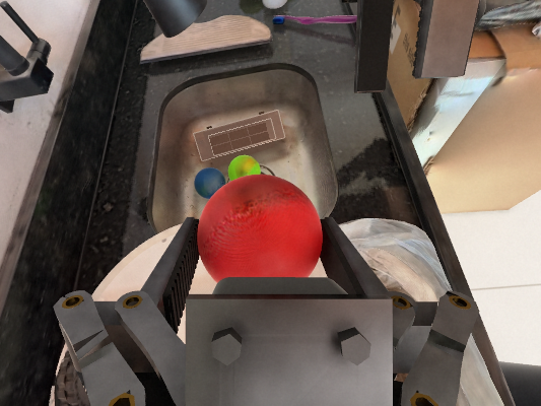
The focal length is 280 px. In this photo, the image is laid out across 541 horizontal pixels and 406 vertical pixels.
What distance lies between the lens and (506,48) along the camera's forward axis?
1.958 ft

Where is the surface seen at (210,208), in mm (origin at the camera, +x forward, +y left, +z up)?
(141, 31, -3)

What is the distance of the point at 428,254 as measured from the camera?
0.351m

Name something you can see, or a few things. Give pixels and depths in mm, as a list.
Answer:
- purple toothbrush [341, 18]: 580 mm
- red ball [265, 244]: 126 mm
- beige curved block [203, 34]: 612 mm

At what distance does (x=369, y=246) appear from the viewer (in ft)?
1.169

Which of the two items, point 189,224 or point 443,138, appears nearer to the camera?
point 189,224

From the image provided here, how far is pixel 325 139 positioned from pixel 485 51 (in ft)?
1.290

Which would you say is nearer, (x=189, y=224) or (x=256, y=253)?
(x=256, y=253)

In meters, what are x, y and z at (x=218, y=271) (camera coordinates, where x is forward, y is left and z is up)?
(0.135, 0.026, -0.033)

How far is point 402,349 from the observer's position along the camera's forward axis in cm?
9.5

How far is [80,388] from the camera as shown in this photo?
0.257 m

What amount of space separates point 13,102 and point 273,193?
428 mm

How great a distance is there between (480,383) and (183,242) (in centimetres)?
32.8

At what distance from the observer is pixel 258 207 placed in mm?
130

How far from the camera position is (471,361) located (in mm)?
296

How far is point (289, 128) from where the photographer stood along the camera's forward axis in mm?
696

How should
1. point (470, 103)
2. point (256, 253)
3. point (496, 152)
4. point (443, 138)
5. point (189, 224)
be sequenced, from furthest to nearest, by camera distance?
point (496, 152) > point (443, 138) > point (470, 103) > point (189, 224) > point (256, 253)

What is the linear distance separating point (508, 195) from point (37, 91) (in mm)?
1493
